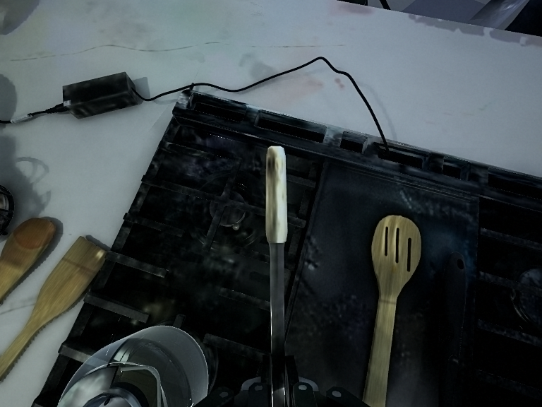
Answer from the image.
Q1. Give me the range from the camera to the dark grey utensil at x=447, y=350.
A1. 26.4 centimeters.

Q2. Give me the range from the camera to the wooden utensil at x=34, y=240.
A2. 34.2 centimeters.

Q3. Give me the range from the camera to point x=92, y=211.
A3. 36.5 centimeters.

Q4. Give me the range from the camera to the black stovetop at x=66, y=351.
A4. 27.9 centimeters.

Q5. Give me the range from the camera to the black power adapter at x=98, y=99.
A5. 39.1 centimeters.

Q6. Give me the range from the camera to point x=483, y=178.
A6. 34.3 centimeters.

